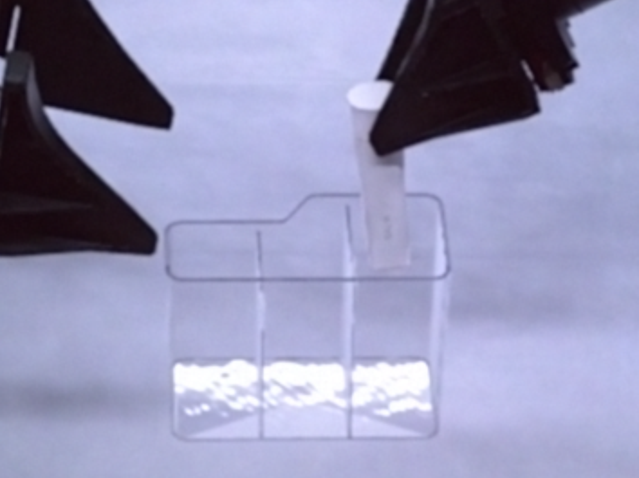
### Of point 295,94 and the white tube bottle located at 385,179, which sits deeper in the scene?
point 295,94

### How far is point 65,269 from the white tube bottle located at 385,179? Answer in metres. Number only.
0.22

### Next, the distance between point 576,435 and the clear plastic divided organizer located at 269,365. Answer in metres. Number only.
0.15

